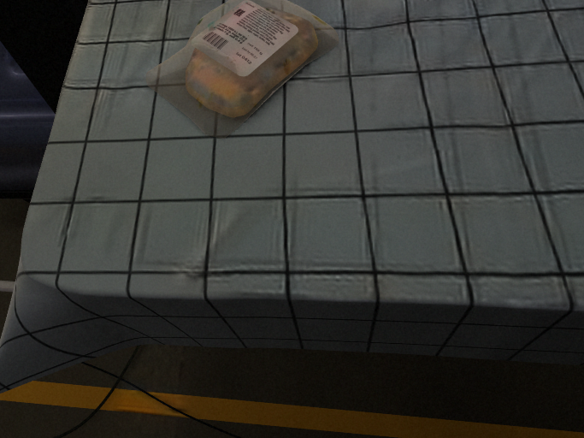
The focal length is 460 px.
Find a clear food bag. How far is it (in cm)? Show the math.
Position in the image: (255, 27)
Edges: (177, 108), (299, 6)
Size in the image = sqrt((299 - 177)^2 + (108 - 6)^2) = 159 px
Physical size ≈ 13.7 cm
Distance = focal length * physical size / size in the image = 460 * 13.7 / 159 = 39.6 cm
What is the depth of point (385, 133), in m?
0.358
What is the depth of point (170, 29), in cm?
44.2
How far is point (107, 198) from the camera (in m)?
0.364
